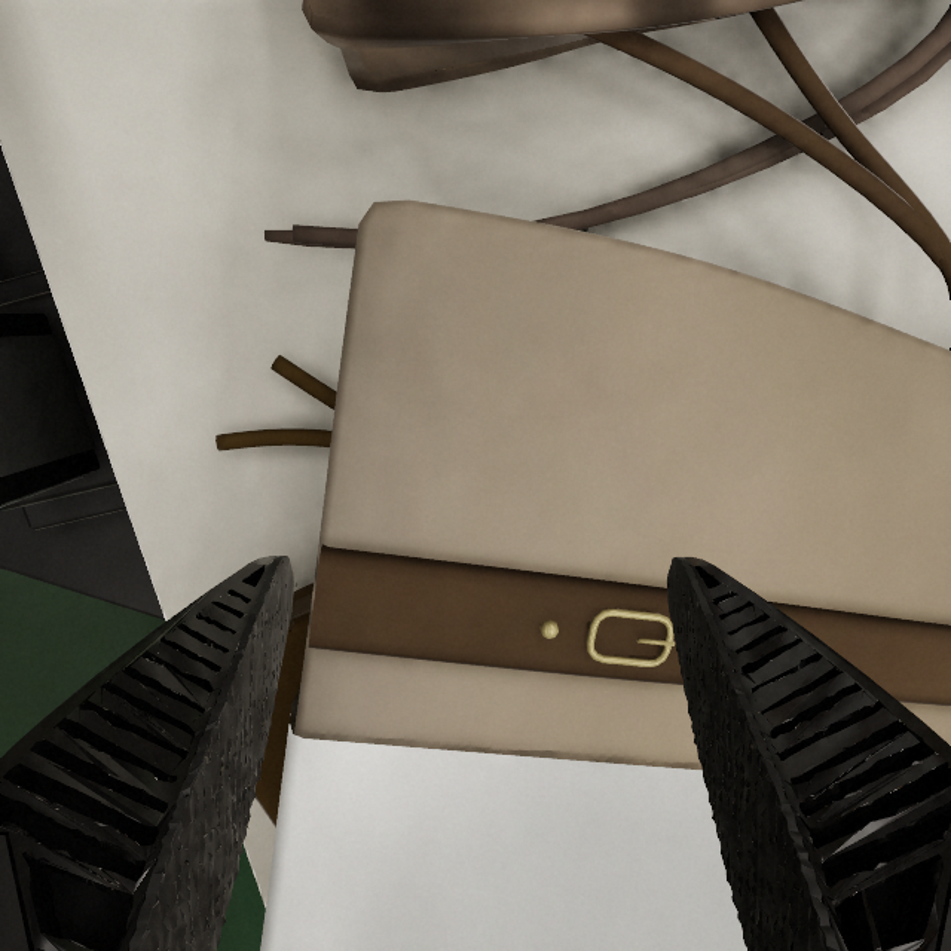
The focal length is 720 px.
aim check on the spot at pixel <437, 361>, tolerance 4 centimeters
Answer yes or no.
yes
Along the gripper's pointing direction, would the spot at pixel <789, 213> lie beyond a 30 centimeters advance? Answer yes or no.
no
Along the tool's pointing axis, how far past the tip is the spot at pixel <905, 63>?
Only counting the approach direction, the spot at pixel <905, 63> is forward of the fingertip plane by 18.1 centimeters.
